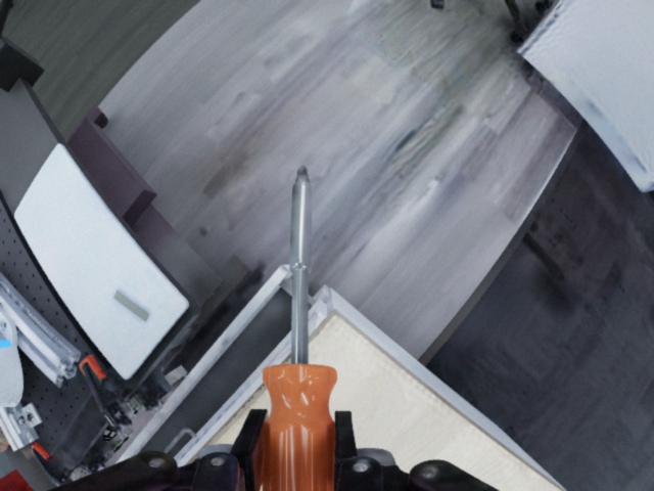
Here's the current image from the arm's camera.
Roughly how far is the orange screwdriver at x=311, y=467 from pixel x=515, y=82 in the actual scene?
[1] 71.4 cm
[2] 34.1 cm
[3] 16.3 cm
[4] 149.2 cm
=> [4] 149.2 cm
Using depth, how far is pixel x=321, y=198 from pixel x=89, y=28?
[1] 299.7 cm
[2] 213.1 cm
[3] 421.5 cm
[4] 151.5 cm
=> [4] 151.5 cm
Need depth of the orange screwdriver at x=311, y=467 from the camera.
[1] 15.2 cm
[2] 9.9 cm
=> [2] 9.9 cm
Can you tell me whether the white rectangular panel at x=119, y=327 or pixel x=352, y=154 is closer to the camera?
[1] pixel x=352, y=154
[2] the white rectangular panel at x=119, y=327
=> [2] the white rectangular panel at x=119, y=327
